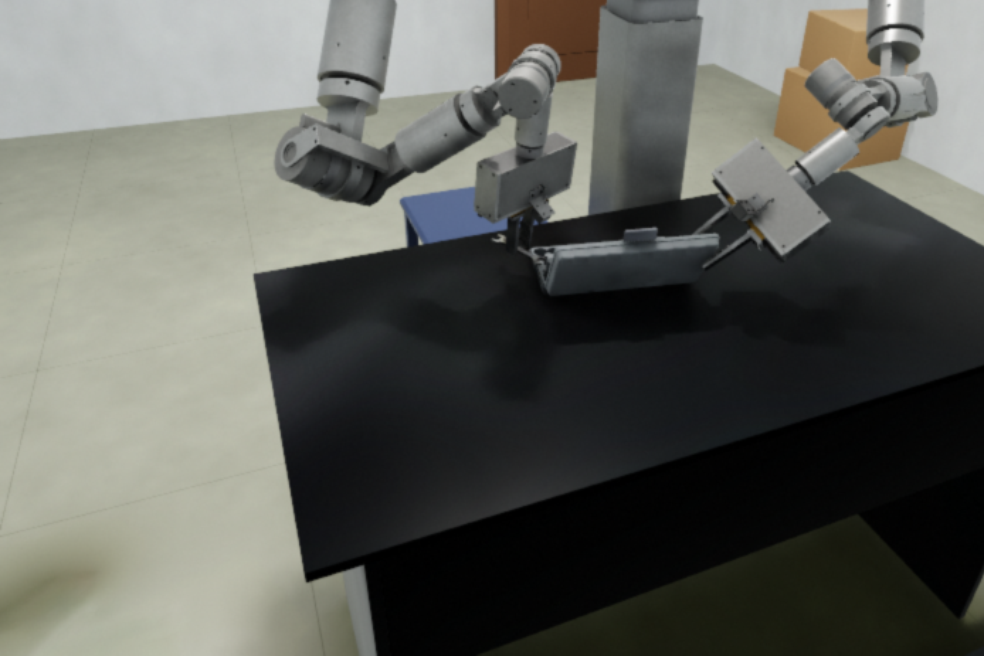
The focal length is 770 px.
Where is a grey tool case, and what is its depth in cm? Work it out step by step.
Location: (655, 268)
Edges: (534, 268), (715, 250)
Size in pixels = √((715 - 534)² + (268 - 250)²) = 182 px
Real size ≈ 28.8 cm
Depth = focal length · real size / size in pixels = 770 · 28.8 / 182 = 121.8 cm
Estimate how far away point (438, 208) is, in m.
2.029
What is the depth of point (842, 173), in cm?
163.9
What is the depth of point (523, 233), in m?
1.218
